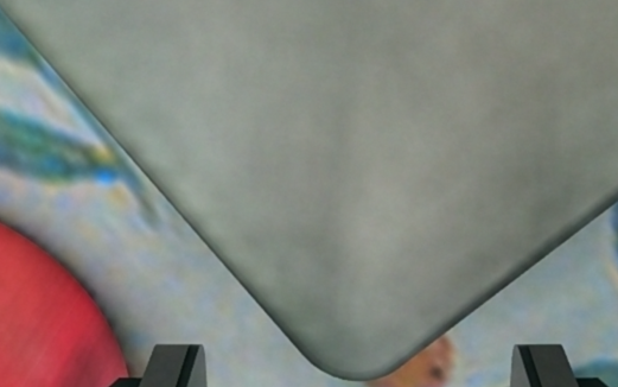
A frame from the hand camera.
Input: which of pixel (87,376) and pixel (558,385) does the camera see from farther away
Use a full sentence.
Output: Given pixel (87,376) and pixel (558,385), the farther one from the lens is pixel (87,376).
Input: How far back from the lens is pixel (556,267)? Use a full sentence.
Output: In this image, the depth of pixel (556,267) is roughly 225 mm.
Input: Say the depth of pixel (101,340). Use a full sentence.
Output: The camera's distance to pixel (101,340) comes out to 239 mm.
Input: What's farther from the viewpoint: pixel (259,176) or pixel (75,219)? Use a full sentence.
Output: Comparing pixel (75,219) and pixel (259,176), the more distant object is pixel (75,219).
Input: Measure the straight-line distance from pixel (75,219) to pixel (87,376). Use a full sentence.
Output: The distance from pixel (75,219) to pixel (87,376) is 35 mm.
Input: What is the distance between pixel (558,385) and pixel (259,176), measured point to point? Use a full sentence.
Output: The distance separating pixel (558,385) and pixel (259,176) is roughly 52 mm.
